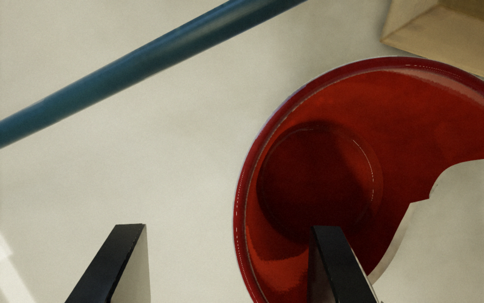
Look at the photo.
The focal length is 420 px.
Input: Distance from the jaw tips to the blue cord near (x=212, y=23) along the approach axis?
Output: 1.7 cm.
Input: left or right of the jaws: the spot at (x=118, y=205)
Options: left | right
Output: left
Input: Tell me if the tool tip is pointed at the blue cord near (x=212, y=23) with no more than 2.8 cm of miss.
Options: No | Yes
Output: No
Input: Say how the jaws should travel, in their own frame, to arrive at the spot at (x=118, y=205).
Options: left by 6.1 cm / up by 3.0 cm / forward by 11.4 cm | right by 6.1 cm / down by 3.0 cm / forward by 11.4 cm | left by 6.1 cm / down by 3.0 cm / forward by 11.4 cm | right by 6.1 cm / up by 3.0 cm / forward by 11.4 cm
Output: left by 6.1 cm / down by 3.0 cm / forward by 11.4 cm
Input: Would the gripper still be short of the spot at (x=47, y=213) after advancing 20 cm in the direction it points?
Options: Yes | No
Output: No
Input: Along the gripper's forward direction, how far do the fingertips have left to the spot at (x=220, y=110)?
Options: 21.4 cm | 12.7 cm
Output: 12.7 cm
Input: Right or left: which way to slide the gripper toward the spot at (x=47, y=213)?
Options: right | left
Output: left
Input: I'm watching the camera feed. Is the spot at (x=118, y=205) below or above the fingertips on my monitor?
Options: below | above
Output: above
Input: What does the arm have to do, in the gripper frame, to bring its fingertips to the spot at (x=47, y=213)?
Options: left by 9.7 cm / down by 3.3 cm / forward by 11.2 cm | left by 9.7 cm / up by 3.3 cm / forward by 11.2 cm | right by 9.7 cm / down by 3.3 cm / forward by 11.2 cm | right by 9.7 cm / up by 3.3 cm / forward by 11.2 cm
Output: left by 9.7 cm / down by 3.3 cm / forward by 11.2 cm
